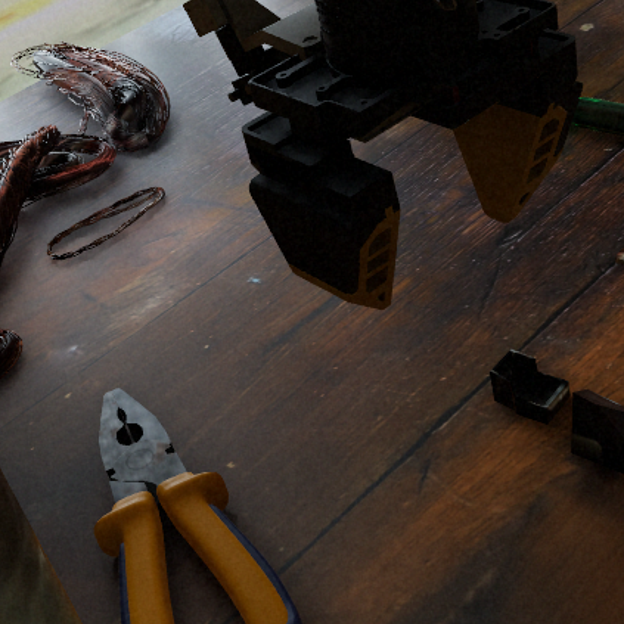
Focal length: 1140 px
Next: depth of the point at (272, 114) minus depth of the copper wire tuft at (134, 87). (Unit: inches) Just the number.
-14.7
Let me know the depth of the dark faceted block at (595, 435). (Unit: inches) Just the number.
17.9
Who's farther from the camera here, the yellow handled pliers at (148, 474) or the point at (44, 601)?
yellow handled pliers at (148, 474)
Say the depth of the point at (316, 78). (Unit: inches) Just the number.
16.6
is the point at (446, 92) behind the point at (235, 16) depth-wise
no
